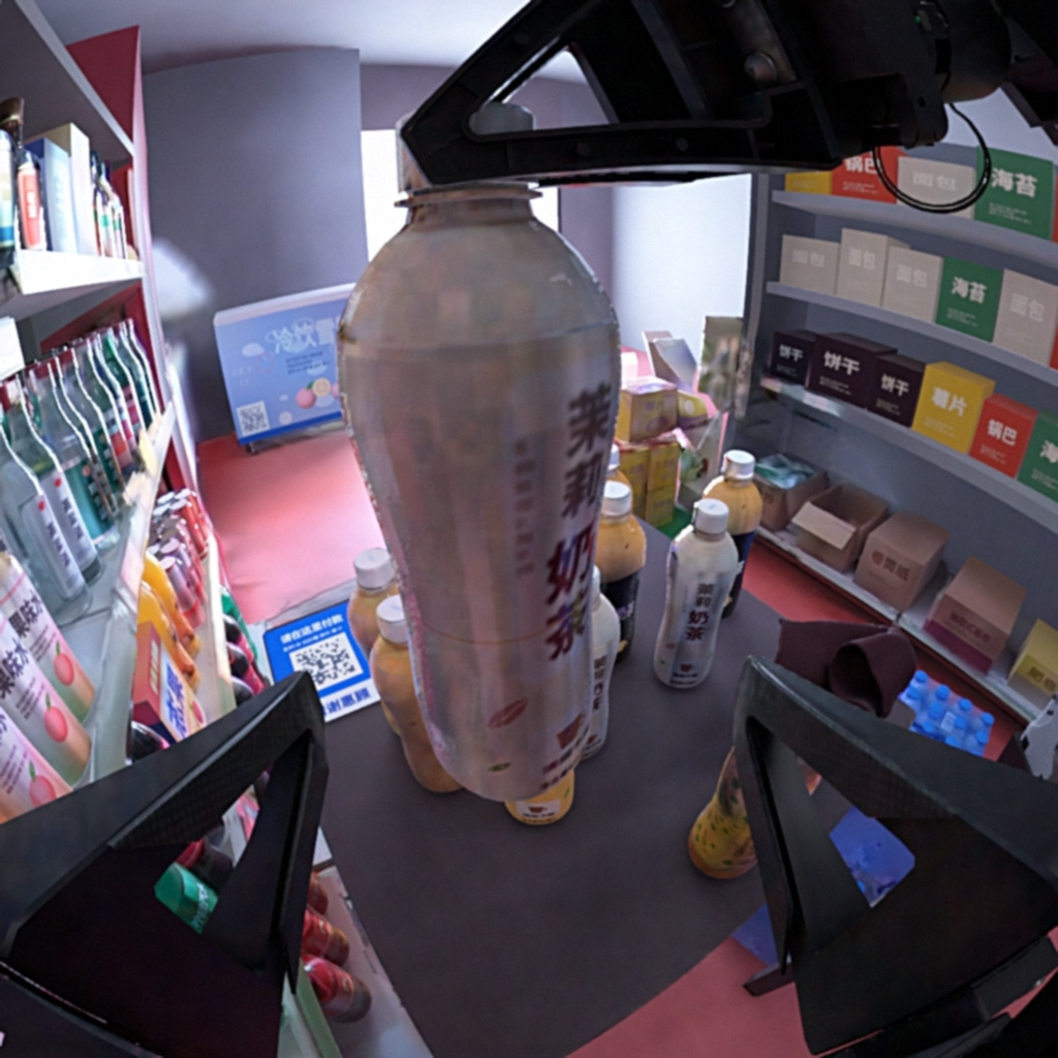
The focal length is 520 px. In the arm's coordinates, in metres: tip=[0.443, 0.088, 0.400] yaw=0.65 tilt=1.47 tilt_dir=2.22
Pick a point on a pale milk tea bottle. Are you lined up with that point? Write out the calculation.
Pale milk tea bottle: at (487, 313)
Going straight down, the gripper lands at: (538, 977)
Offset right in the image ~ -0.005 m
Offset up in the image ~ 0.029 m
Image right, in the arm's axes = (cos(yaw), sin(yaw)) = (cos(0.65), sin(0.65)) = (0.796, 0.605)
Image up, in the arm's axes = (-sin(yaw), cos(yaw)) = (-0.605, 0.796)
Move = offset right * image right + offset up * image up = -0.005 * (0.796, 0.605) + 0.029 * (-0.605, 0.796) = (-0.022, 0.020) m
Target = tip + move = (0.443, 0.088) + (-0.022, 0.020) = (0.421, 0.108) m
Distance to move = sqrt((-0.022)**2 + 0.020**2) = 0.030 m
Lined up (within 0.02 m)? 0.030 >= 0.02, so no
